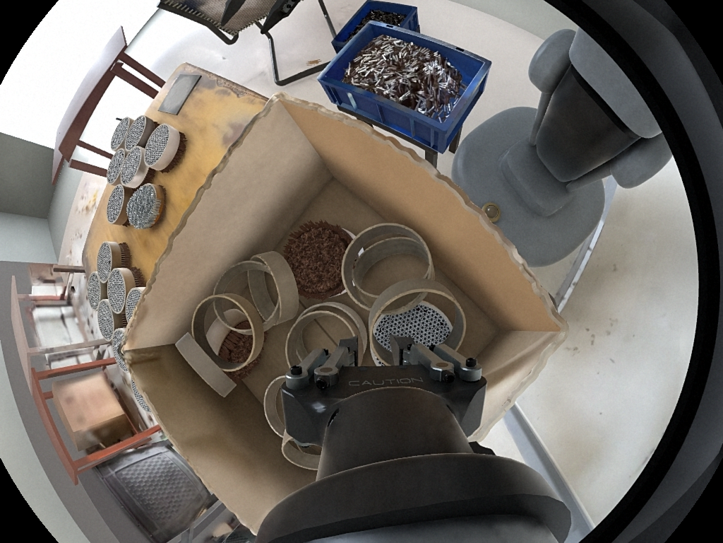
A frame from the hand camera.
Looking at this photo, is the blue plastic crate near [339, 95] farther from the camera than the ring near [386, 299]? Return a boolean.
True
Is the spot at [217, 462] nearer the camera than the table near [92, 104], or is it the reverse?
spot at [217, 462]
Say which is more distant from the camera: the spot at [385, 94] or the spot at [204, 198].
spot at [385, 94]
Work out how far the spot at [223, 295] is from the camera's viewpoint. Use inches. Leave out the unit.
11.0
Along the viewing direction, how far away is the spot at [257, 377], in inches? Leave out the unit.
15.1
